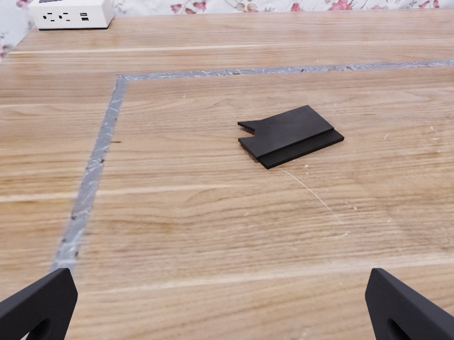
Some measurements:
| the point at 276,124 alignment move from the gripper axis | Right: 6 centimeters, then down: 5 centimeters |
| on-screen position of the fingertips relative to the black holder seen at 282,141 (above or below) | Below |
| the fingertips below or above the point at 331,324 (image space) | Above |
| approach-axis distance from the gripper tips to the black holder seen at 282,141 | 27 centimeters |
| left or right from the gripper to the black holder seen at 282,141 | Right |
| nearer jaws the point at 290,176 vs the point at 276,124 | The point at 290,176 |
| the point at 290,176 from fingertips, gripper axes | Right: 7 centimeters, then down: 9 centimeters, then forward: 23 centimeters |
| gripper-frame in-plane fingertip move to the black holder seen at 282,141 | Right: 6 centimeters, then down: 6 centimeters |
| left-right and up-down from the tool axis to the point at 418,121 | Right: 26 centimeters, then down: 6 centimeters |
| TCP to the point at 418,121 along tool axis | 33 centimeters |
